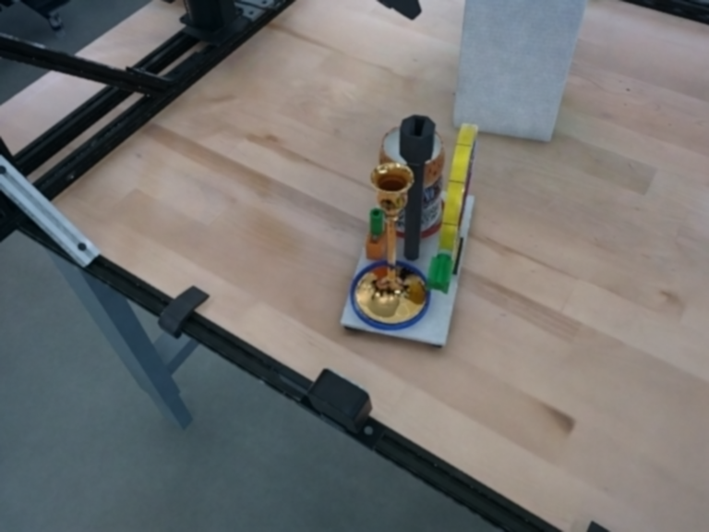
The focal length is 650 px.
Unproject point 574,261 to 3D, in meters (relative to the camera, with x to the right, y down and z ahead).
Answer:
(0.221, -0.004, 0.648)

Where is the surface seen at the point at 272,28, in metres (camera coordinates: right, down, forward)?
(-0.116, -0.337, 0.915)

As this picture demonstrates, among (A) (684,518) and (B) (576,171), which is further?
(B) (576,171)

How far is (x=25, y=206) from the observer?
63.5 centimetres

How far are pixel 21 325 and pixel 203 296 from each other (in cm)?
122.8

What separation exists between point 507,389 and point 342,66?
494 millimetres

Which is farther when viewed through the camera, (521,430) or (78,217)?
(78,217)

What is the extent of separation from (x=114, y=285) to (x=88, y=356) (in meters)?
1.021

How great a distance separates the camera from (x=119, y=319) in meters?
1.079

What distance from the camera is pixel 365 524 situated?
4.299 feet

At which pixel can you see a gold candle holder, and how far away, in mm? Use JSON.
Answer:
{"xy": [393, 306], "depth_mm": 592}

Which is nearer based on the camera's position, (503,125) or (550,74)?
(550,74)

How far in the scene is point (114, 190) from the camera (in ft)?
2.412

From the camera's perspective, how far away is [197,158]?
0.761 meters

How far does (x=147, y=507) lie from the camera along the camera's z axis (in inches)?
53.14

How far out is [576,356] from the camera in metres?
0.585

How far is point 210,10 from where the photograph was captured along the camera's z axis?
0.837 metres

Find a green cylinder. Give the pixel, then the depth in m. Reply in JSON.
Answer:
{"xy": [377, 222], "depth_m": 0.604}

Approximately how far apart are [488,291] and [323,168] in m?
0.243
